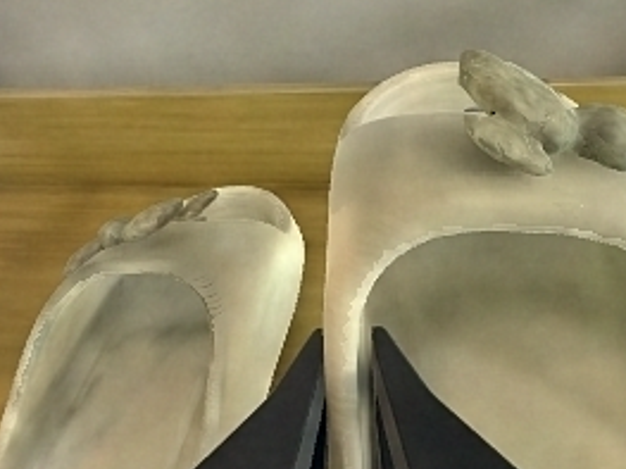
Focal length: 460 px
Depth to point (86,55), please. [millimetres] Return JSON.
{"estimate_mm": 361}

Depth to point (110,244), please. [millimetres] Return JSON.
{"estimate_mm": 207}

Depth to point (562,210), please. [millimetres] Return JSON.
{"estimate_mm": 71}

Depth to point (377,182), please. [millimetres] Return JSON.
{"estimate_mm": 89}

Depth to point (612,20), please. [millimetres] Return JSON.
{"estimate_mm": 259}

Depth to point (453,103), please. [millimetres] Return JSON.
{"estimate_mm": 163}

